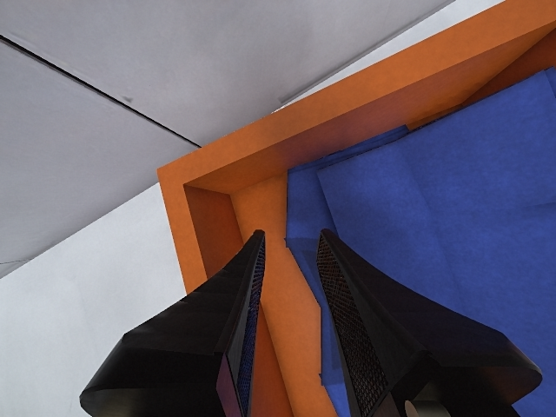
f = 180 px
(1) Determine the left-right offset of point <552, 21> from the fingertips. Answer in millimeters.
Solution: right by 132
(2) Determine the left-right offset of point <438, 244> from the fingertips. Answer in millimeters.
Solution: right by 127
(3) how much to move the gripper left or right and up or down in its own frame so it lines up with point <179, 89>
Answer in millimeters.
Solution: left by 87, up by 85
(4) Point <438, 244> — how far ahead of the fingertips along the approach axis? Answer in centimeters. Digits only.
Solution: 4
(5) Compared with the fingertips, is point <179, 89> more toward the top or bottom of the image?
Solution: top
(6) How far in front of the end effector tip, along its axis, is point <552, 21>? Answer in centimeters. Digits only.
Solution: 4
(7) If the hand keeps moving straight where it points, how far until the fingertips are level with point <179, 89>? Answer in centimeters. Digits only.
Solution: 9
